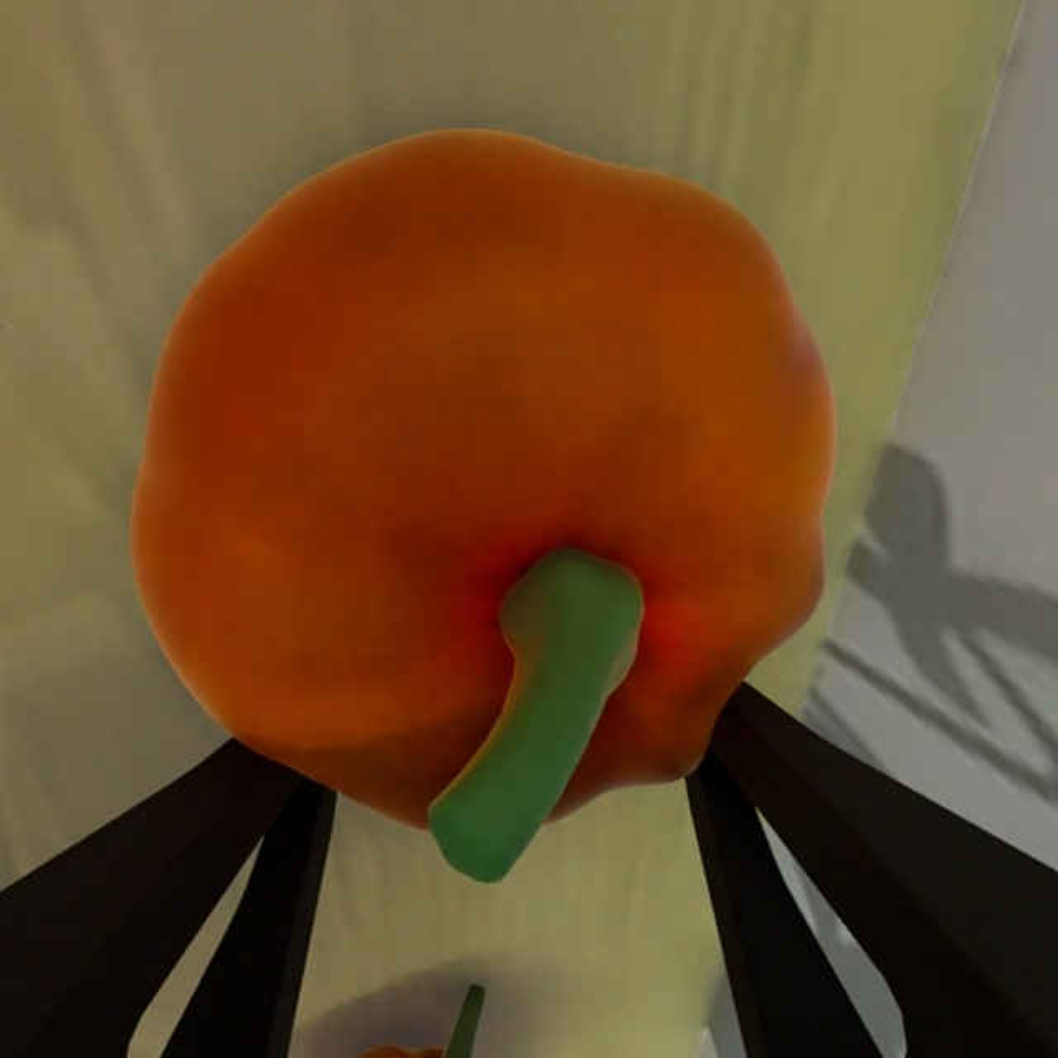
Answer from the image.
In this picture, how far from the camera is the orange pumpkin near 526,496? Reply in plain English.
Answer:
About 5.6 centimetres.
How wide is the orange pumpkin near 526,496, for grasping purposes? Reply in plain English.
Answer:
About 6.6 centimetres, judging by the image.
